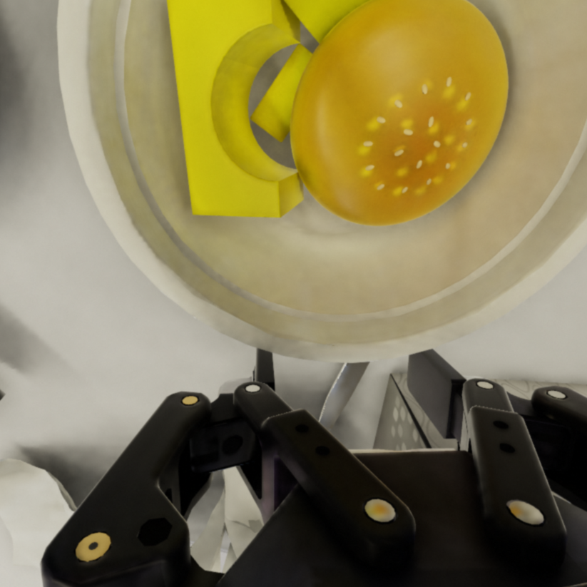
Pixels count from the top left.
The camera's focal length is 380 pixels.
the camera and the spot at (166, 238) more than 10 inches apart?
no
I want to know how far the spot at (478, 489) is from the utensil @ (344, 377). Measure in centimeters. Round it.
~12 centimeters
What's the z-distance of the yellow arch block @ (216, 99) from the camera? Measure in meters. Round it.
~0.11 meters
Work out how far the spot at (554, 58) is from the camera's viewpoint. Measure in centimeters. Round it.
~11 centimeters
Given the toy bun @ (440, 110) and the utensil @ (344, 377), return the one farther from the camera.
the utensil
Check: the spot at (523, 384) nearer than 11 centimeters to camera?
no
